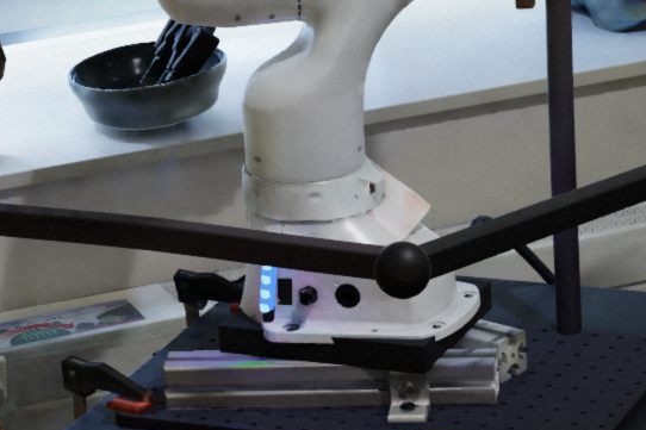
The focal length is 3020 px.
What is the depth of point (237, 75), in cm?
370.5
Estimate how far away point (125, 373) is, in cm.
339.7
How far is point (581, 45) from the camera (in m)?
3.719
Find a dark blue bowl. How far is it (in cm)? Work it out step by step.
Pixel: (122, 72)
Opposite edges: (69, 85), (219, 85)
Size in pixels = 219 - 69 = 150 px
Real size: about 17.4 cm
Distance from the camera = focal length * real size / size in pixels = 3020 * 17.4 / 150 = 350.3 cm
